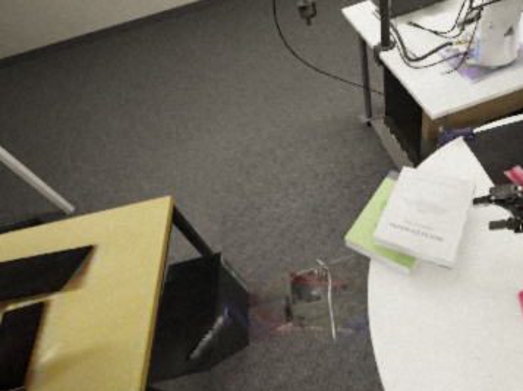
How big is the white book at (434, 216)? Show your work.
Physical size ~ 18.2 cm
Edge pixels: (388, 201), (464, 226)
Apparent size = sqrt((464 - 388)**2 + (226 - 201)**2) = 80 px
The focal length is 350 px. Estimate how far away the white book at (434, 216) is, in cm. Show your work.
Distance from the camera = focal length * physical size / apparent size = 350 * 18.2 / 80 = 79.6 cm
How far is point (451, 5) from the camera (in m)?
1.531
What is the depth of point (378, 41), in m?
1.469
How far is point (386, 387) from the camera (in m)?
0.711
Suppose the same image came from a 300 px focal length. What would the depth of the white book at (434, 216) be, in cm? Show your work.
Distance from the camera = focal length * physical size / apparent size = 300 * 18.2 / 80 = 68.2 cm
